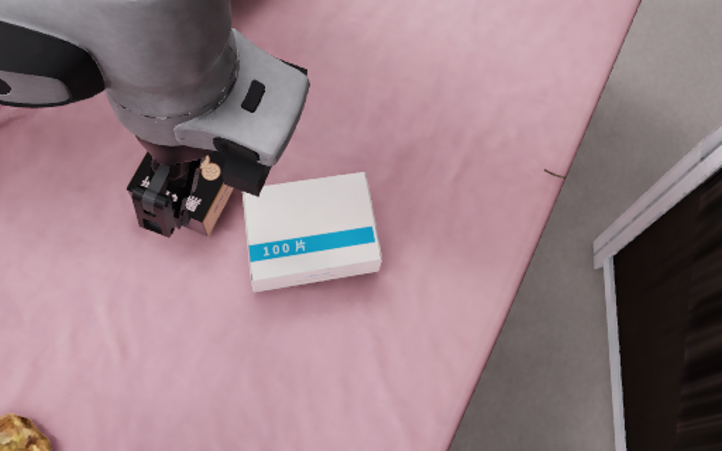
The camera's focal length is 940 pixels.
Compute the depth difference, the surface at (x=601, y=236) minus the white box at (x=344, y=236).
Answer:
Estimated 31 inches.
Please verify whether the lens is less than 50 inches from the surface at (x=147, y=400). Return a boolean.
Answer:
true
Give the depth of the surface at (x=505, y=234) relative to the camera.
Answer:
Roughly 38 inches.
